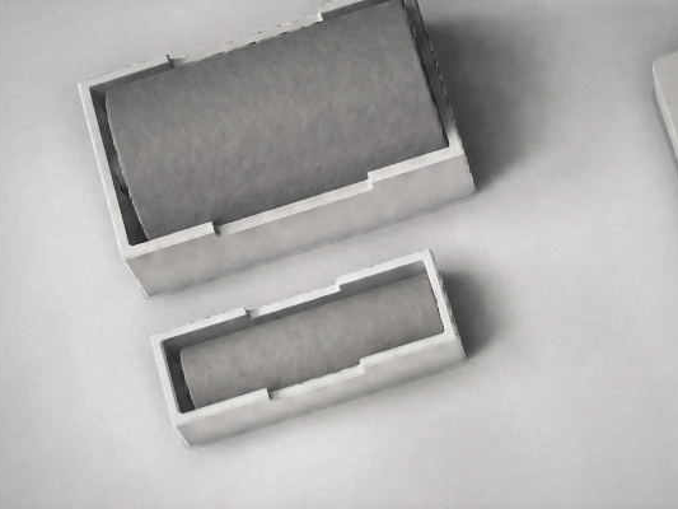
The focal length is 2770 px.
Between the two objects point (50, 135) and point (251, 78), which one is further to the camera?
point (50, 135)

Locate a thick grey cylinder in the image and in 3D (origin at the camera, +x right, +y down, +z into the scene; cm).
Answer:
(323, 121), at (-0.3, -2.4, 50.8)

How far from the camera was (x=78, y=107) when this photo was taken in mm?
551

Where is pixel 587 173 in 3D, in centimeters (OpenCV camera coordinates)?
(4.7, -1.5, 52.9)

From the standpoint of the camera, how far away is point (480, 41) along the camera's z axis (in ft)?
1.78

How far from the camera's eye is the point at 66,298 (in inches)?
21.14

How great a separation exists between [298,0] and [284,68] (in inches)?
1.72

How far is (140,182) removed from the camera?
0.51 metres

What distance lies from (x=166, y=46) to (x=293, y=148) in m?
0.06

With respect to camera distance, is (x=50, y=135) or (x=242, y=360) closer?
(x=242, y=360)

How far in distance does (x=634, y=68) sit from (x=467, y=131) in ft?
0.11

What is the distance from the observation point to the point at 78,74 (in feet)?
1.82

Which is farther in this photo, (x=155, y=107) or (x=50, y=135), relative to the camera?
(x=50, y=135)

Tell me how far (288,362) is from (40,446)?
5.3 centimetres

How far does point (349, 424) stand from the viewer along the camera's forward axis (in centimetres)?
51.9

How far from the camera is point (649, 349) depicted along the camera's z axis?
0.51 m

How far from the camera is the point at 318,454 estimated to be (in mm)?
518

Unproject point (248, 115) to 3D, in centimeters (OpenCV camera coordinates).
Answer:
(-1.7, -2.6, 50.9)
